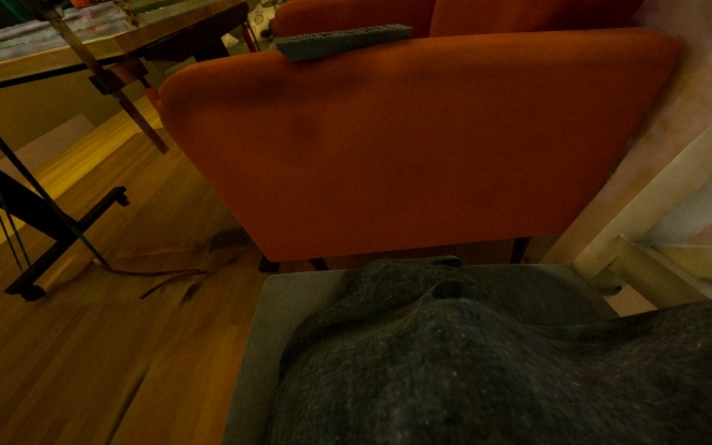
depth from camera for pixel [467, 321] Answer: About 116 millimetres.
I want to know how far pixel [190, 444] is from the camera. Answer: About 681 millimetres.
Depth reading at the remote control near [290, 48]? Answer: About 296 millimetres.
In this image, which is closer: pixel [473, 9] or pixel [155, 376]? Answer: Pixel [473, 9].
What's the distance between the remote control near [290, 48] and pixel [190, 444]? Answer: About 922 millimetres.
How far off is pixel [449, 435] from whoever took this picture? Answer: About 91 millimetres.
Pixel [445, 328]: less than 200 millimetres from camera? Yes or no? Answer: Yes.
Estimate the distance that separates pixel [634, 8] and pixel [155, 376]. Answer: About 1341 millimetres.
